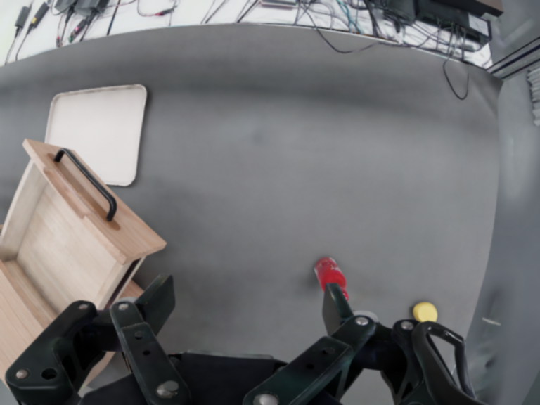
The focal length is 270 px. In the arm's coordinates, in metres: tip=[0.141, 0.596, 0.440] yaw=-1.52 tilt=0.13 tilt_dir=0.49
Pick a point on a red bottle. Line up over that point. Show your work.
Red bottle: at (331, 271)
Going straight down, the gripper lands at: (278, 215)
Offset right in the image ≈ 0.111 m
Offset up in the image ≈ -0.096 m
Image right, in the arm's axes = (cos(yaw), sin(yaw)) = (cos(-1.52), sin(-1.52)) = (0.051, -0.999)
Image up, in the arm's axes = (-sin(yaw), cos(yaw)) = (0.999, 0.051)
Move = offset right × image right + offset up × image up = 0.111 × (0.051, -0.999) + (-0.096) × (0.999, 0.051) = (-0.090, -0.116) m
Goal = tip + move = (0.141, 0.596) + (-0.090, -0.116) = (0.051, 0.480) m
Distance to move = √((-0.090)² + (-0.116)²) = 0.147 m
Lined up already (within 0.02 m)? 0.147 ≥ 0.02, so no
